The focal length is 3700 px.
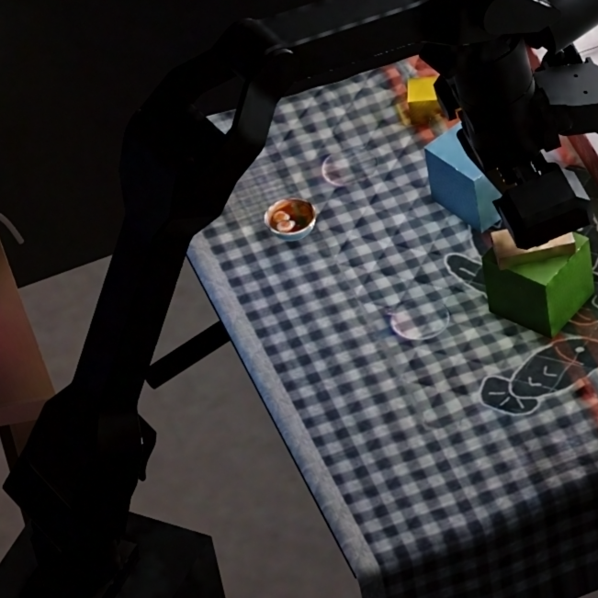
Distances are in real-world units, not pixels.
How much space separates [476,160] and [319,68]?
26.7cm

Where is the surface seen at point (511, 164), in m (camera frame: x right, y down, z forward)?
(0.158, -0.100, 2.755)

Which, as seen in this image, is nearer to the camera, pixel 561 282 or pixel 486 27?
pixel 486 27

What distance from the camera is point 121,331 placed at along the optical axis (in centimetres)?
261.7

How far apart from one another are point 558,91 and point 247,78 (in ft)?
1.009

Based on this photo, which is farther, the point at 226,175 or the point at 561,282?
the point at 561,282

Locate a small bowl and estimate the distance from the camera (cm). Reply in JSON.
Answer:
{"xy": [293, 223], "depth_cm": 298.0}

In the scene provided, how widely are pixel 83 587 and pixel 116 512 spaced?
0.261ft

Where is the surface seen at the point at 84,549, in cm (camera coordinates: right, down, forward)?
(-15.5, 18.2, 268.5)

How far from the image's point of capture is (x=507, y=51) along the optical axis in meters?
2.681

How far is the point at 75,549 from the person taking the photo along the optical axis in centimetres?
267.8

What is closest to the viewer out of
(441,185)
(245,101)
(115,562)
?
(245,101)

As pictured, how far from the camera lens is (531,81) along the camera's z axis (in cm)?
272.2

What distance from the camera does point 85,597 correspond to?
2734 mm

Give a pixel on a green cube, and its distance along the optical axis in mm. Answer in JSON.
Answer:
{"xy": [531, 303], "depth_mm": 2859}

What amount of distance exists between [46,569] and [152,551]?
0.309 ft

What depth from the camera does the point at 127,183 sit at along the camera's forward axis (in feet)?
8.502

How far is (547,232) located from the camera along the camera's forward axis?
271.9 cm

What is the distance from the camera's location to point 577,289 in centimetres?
287.8
